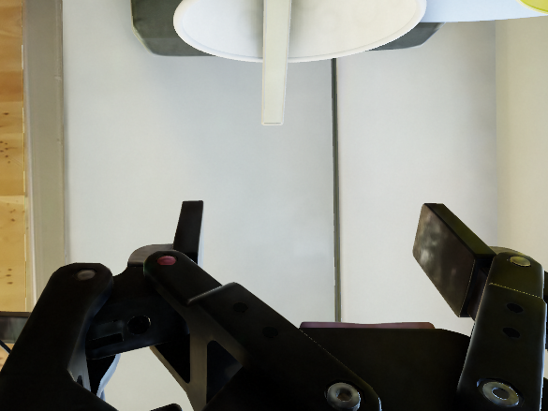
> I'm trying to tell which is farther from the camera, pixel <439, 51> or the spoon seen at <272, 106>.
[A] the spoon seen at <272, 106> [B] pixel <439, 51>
B
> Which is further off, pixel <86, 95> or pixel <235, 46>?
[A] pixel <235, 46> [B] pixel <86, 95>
B
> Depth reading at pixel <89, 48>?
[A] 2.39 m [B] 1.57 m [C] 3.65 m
B
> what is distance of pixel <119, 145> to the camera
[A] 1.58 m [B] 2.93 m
A
